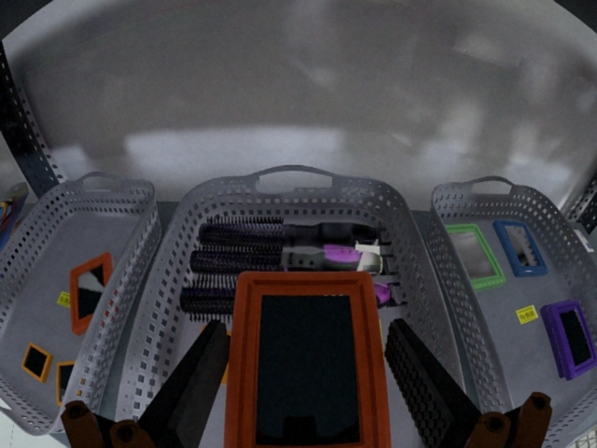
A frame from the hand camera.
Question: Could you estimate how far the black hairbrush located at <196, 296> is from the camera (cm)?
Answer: 24.2 cm

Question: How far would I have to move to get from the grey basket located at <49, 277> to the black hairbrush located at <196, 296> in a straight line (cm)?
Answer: 28.4 cm

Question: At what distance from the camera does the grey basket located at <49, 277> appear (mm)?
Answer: 277 mm

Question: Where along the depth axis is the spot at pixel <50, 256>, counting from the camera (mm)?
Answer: 305 mm

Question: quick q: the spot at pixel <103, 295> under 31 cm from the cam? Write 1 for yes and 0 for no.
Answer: 1

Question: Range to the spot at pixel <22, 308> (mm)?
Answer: 234 mm

